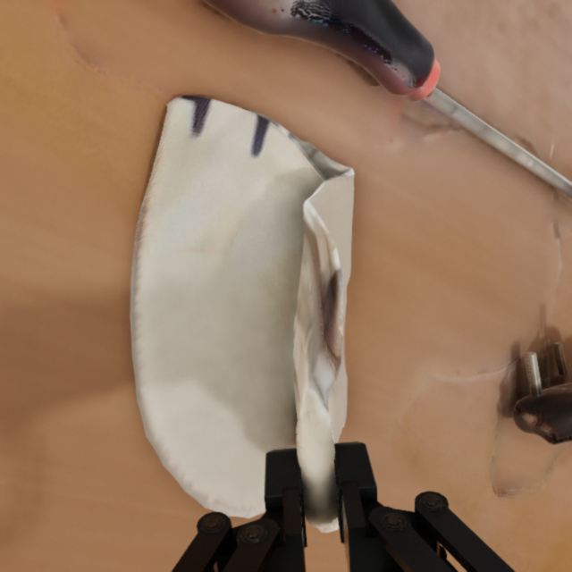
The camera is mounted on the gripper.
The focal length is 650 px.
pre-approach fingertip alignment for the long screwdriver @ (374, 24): 2.0 cm to the right, then 10.4 cm up
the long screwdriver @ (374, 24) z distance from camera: 19.3 cm
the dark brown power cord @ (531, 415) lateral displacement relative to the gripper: 10.3 cm to the right
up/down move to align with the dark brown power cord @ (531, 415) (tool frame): 5.7 cm down
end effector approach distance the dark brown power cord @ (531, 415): 9.3 cm
